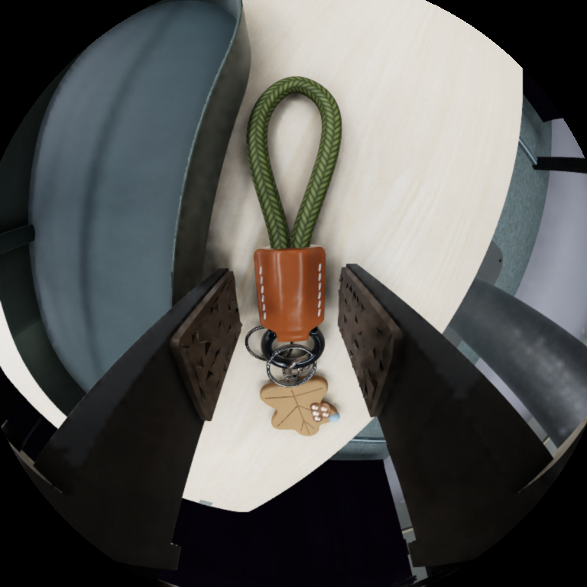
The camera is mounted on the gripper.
<question>camera to the keychain at pixel <290, 277> distance pls
Spell it out.</question>
<answer>seventy-five millimetres</answer>
<question>is pixel <241, 315> more distant from the lens than pixel <374, 157></question>
<answer>yes</answer>
<question>depth from camera for pixel <242, 483>
Spell it out.</question>
<answer>one hundred seventy-one millimetres</answer>
<question>At what distance from the camera does pixel <211, 176> appear? Spell it out.</question>
<answer>sixty-two millimetres</answer>
<question>How much distance separates the camera from pixel <456, 189>? Spell it out.</question>
<answer>seventy-four millimetres</answer>
<question>Between pixel <241, 315> and the keychain at pixel <290, 277>, how far is it? Spell it out.</question>
<answer>thirty-three millimetres</answer>
<question>Work out how far pixel <371, 137> is from the camera's viewpoint. Spell it out.</question>
<answer>sixty-seven millimetres</answer>
